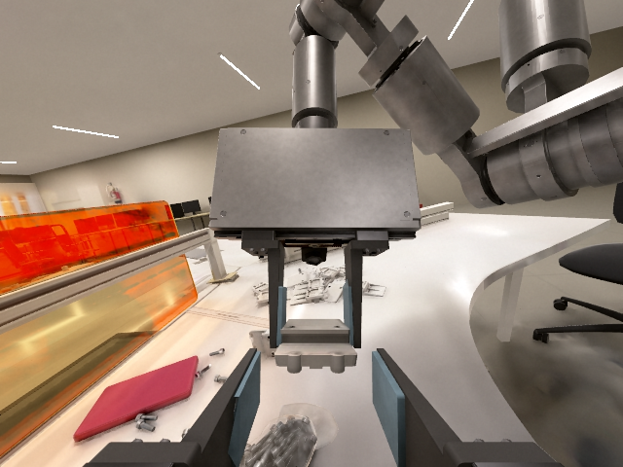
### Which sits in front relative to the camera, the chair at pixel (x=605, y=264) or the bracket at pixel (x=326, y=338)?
the bracket

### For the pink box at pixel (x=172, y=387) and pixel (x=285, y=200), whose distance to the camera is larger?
the pink box at pixel (x=172, y=387)

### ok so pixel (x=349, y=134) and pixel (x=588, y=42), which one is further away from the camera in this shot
pixel (x=588, y=42)

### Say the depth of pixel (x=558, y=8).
0.218 m

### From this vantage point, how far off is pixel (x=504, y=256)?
0.591 m

